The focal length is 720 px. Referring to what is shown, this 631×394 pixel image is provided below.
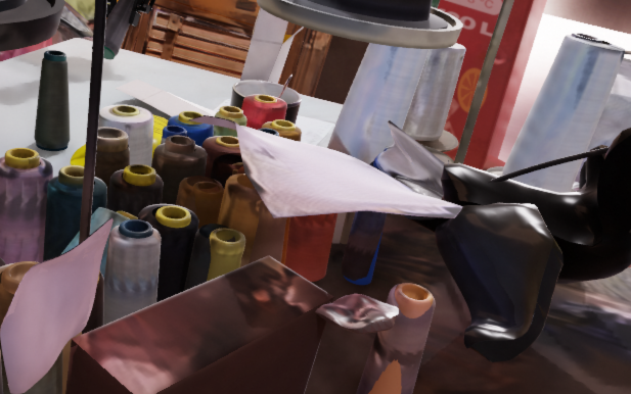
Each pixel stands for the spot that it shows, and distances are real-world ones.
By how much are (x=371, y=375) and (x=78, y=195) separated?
24.0cm

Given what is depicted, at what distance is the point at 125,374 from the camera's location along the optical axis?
34.2cm

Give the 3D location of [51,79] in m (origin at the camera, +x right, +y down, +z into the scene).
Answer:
(-0.283, -0.127, 0.767)

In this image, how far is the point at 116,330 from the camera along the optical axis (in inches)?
14.50

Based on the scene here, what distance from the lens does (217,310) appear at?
1.315 ft

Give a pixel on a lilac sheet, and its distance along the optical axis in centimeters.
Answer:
(291, 171), 48.3 centimeters

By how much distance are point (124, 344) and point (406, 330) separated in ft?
0.580

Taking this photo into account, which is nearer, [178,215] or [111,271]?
[111,271]

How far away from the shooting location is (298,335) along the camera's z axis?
1.382ft

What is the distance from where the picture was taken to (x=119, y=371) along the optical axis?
1.127 feet

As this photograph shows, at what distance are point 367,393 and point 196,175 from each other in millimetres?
225

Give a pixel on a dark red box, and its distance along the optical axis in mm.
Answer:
(251, 361), 391 mm

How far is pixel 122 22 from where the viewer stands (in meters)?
1.067

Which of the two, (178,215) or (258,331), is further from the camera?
(178,215)

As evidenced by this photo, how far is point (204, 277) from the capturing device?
484 mm

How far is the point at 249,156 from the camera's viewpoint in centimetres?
48.1

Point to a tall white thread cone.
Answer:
(584, 100)

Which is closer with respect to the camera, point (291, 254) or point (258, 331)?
point (258, 331)

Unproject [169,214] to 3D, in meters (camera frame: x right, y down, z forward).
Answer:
(-0.104, 0.013, 0.506)

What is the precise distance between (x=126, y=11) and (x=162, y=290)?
68.7 centimetres
